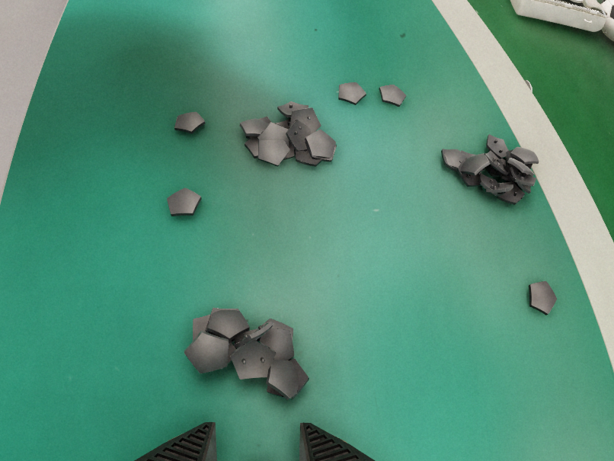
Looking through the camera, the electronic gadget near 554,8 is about 395 mm away.
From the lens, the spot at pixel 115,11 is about 350 mm away.
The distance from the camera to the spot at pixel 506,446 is 196 mm.
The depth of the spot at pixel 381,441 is 195 mm.
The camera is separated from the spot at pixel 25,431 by 179 mm.
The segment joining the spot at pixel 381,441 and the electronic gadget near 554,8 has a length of 441 mm.
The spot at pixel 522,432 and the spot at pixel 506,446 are 11 mm apart.
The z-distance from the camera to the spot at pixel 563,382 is 213 mm.
